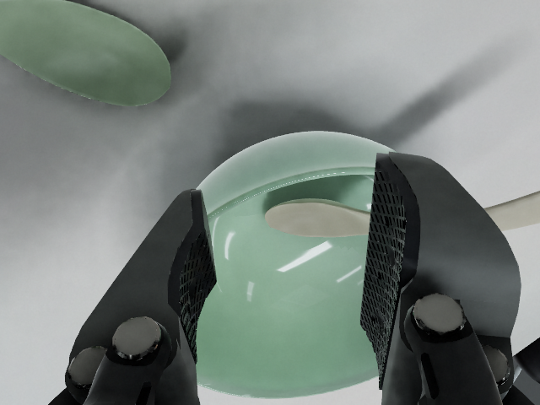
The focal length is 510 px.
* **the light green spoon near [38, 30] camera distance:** 19.4cm
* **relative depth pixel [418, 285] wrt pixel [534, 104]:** -17.4cm
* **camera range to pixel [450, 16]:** 22.2cm
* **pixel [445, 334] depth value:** 7.6cm
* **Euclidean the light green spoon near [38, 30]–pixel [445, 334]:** 18.5cm
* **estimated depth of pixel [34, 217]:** 25.8cm
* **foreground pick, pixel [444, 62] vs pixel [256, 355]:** pixel [444, 62]
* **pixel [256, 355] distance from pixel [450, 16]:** 19.4cm
